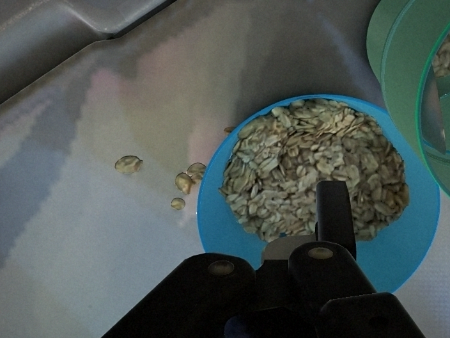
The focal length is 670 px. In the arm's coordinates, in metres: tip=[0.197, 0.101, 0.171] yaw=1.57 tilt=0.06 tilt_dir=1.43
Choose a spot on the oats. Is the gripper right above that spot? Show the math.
Oats: pixel (323, 111)
Going straight down, the gripper lands at: (328, 58)
Offset right in the image ≈ -0.004 m
Offset up in the image ≈ -0.021 m
Image right, in the arm's axes = (cos(yaw), sin(yaw)) = (cos(1.57), sin(1.57)) = (0.001, 1.000)
Image up, in the arm's axes = (-sin(yaw), cos(yaw)) = (-1.000, 0.001)
Move = offset right × image right + offset up × image up = -0.004 × (0.001, 1.000) + (-0.021) × (-1.000, 0.001) = (0.021, -0.004) m
Target = tip + move = (0.197, 0.101) + (0.021, -0.004) = (0.218, 0.097) m
Length of the move = √(0.021² + (-0.004)²) = 0.021 m
Lined up (within 0.02 m)? 0.021 ≥ 0.02, so no
